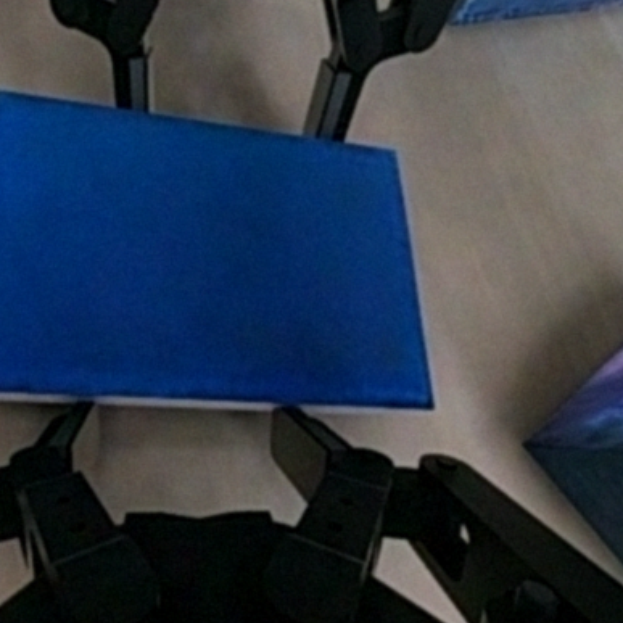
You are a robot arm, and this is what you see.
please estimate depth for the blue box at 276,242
In camera coordinates, the blue box at 276,242 has a depth of 14.4 centimeters.

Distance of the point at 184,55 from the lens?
The point at 184,55 sits 20.7 centimeters from the camera.

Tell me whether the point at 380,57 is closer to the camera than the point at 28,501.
no

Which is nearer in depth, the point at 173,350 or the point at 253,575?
Comparing the point at 173,350 with the point at 253,575, the nearer to the camera is the point at 253,575.

